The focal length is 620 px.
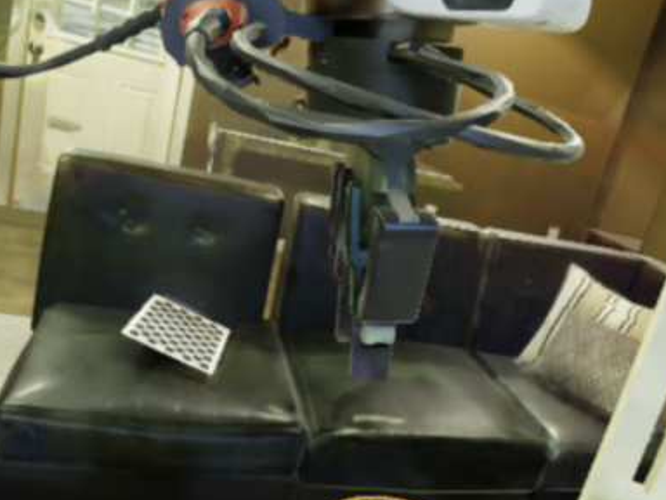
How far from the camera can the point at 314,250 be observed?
1780mm

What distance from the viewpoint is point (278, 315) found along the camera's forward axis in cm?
182.0

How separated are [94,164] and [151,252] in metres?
0.266

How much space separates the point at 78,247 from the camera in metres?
1.629

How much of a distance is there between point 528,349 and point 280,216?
2.839 ft

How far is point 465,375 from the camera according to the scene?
1.706 meters

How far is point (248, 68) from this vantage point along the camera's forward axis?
26.8 cm

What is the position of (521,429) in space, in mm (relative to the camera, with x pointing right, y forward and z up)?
(455, 1490, -435)

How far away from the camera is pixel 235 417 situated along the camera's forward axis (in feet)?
4.284

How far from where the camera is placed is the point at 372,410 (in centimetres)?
143.2

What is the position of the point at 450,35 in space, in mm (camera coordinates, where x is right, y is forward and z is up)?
(55, 292, 100)

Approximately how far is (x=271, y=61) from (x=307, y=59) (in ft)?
0.492

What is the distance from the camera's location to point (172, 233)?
1677 mm

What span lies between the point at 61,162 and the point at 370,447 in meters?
1.039

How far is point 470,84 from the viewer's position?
24.9 cm

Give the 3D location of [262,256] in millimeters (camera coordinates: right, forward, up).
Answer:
(-195, 1744, -18)
